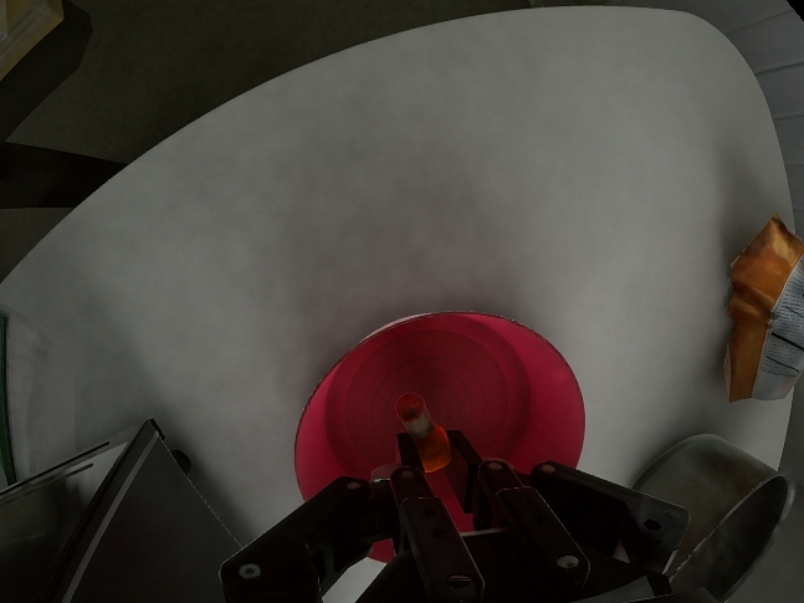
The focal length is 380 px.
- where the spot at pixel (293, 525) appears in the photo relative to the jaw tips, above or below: below
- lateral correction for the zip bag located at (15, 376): 0.260 m left
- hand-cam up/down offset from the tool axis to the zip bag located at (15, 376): 0.028 m up
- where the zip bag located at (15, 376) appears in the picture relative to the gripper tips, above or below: above
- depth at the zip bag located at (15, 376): 0.177 m
